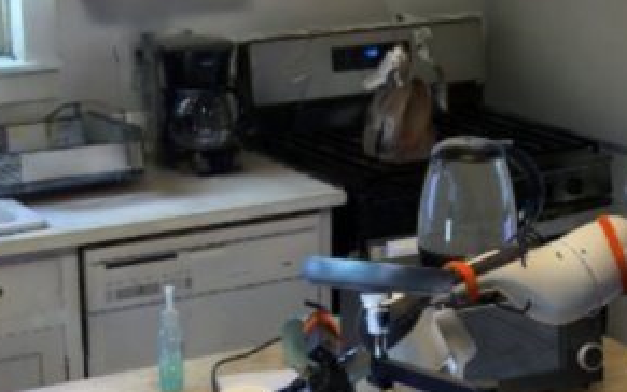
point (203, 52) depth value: 13.0 ft
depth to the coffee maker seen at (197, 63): 13.1 ft
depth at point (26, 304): 11.7 ft
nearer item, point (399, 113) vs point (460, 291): Point (460, 291)
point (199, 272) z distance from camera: 12.3 ft
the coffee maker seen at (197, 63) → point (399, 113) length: 1.7 ft
